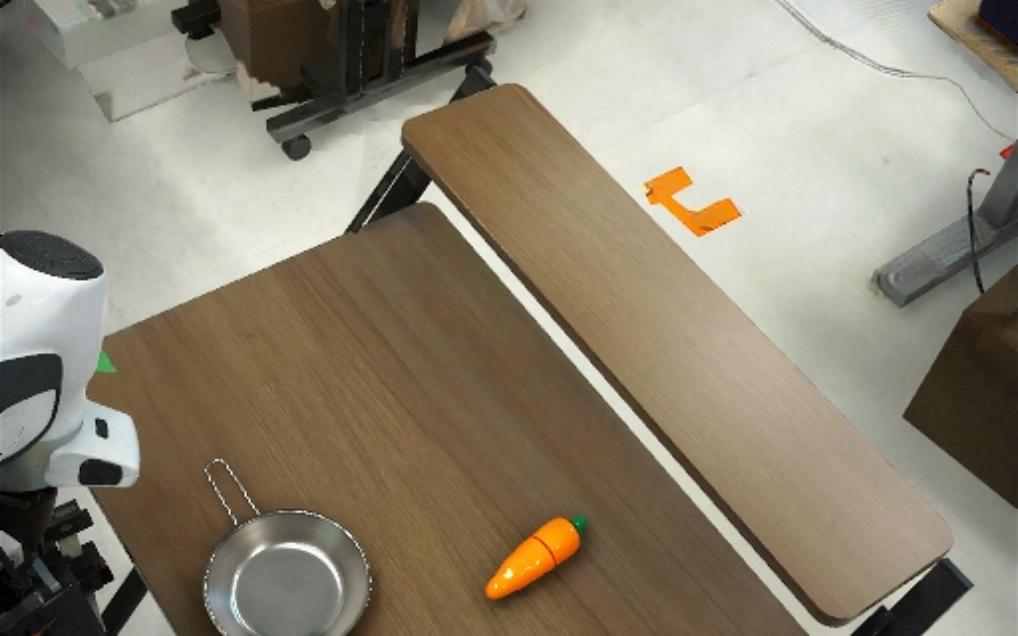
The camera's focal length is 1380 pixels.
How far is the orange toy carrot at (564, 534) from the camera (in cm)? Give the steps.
Actual size: about 3.2 cm
Opposite edges: (553, 520), (576, 549)
Apparent size = sqrt((576 - 553)^2 + (549 - 520)^2) = 37 px
Distance = focal length * actual size / apparent size = 1380 * 3.2 / 37 = 119.4 cm
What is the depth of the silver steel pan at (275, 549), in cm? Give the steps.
Actual size: about 12.2 cm
Opposite edges: (214, 547), (361, 547)
Apparent size = 361 - 214 = 147 px
Distance = focal length * actual size / apparent size = 1380 * 12.2 / 147 = 114.5 cm
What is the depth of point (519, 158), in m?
1.335
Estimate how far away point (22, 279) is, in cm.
87.5
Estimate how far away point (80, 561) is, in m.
1.181
